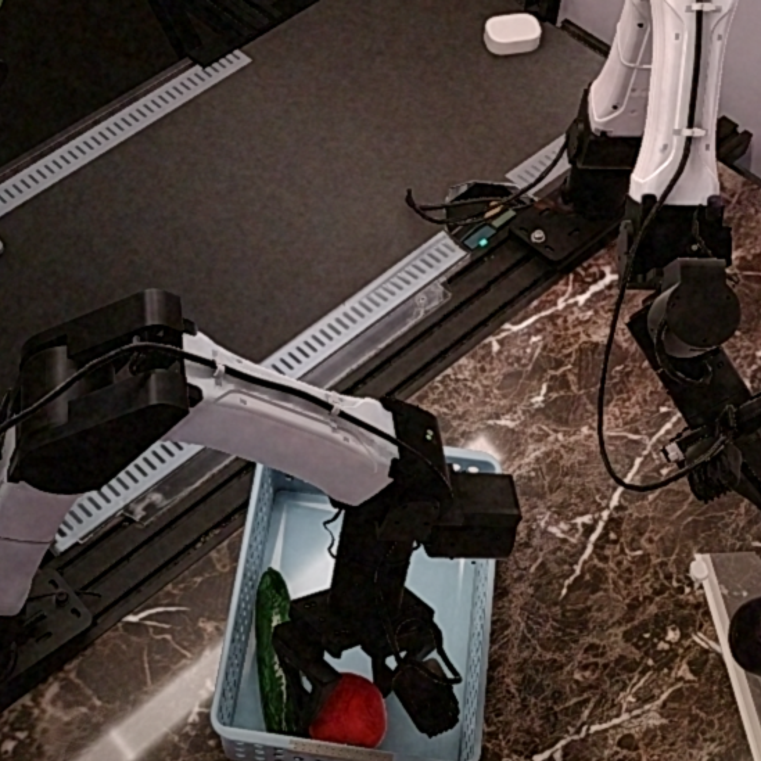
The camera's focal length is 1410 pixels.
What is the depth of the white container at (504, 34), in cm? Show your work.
True span ~ 6.5 cm
Opposite edges: (483, 37), (540, 31)
Span in pixels = sqrt((540 - 483)**2 + (37 - 31)**2) = 57 px
Distance = focal length * true span / span in pixels = 1410 * 6.5 / 57 = 160.8 cm
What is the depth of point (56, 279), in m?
1.477
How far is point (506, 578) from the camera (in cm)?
126.0
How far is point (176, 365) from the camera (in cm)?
88.1
